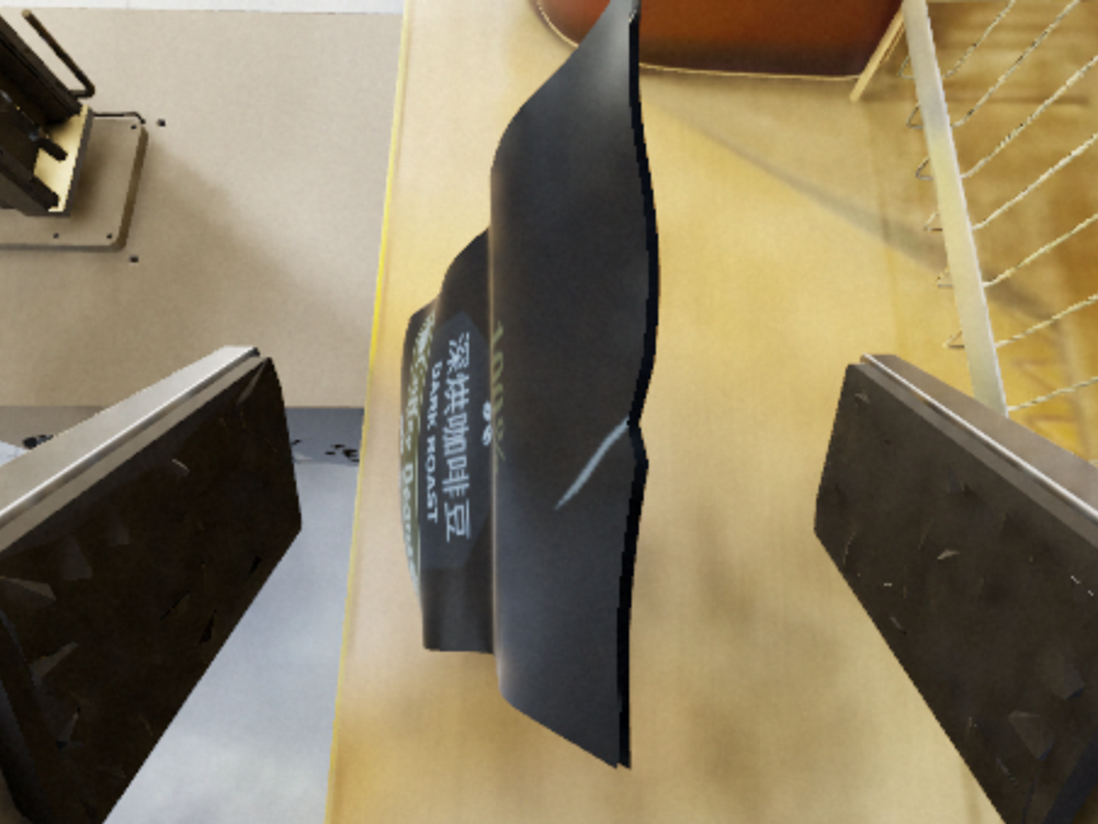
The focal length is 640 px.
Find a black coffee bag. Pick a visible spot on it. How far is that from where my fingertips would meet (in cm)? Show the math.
Where the fingertips would meet: pixel (560, 448), depth ≈ 8.2 cm
Black coffee bag: pixel (489, 552), depth ≈ 16.2 cm
Forward = object depth − fingertip depth = 16.2 − 8.2 = 8.0 cm
Right of the fingertips ≈ -1.8 cm
Down from the fingertips ≈ 2.8 cm
Distance = √(forward² + right² + down²) = √(8.0² + (-1.8)² + 2.8²) = 8.7 cm
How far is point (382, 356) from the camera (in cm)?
31.8
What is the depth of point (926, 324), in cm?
32.9
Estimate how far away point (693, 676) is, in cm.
28.1
